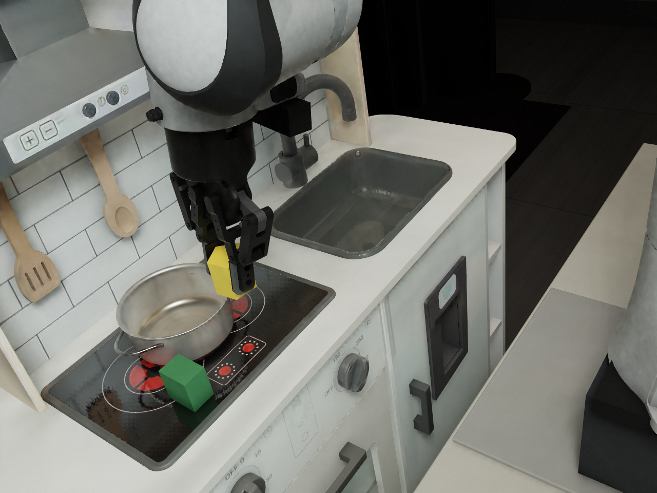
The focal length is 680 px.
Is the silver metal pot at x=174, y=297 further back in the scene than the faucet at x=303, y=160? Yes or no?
No
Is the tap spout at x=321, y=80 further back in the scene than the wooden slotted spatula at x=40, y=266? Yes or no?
Yes
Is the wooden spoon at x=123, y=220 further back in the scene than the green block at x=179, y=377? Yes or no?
Yes
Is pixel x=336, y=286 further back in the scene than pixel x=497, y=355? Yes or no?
No
